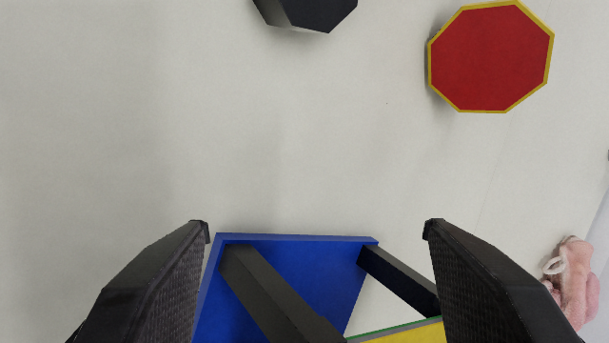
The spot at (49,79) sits 4.5 inches from the camera.
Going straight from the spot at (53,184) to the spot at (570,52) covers 16.1 inches.
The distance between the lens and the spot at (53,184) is 5.0 inches.
